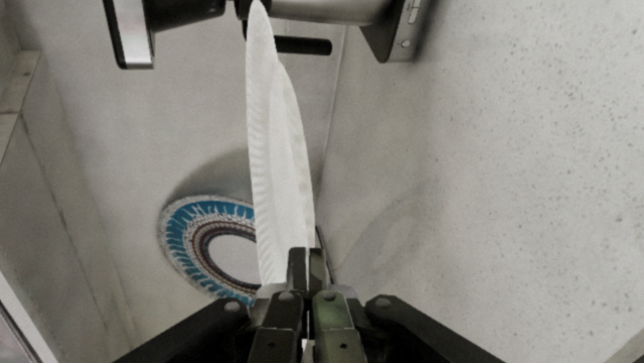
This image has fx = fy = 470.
The Euclidean distance from the surface at (x=517, y=142) to the surface at (x=13, y=361) measures 74.2 cm.
The white paper plate @ (x=282, y=156) lies at roughly 31.2 cm from the camera.
The surface at (x=517, y=91) has a depth from the camera of 39.5 cm.
From where the picture was taken, the surface at (x=28, y=356) is about 67.8 cm away.
The surface at (x=459, y=167) has a depth from the camera of 49.4 cm.
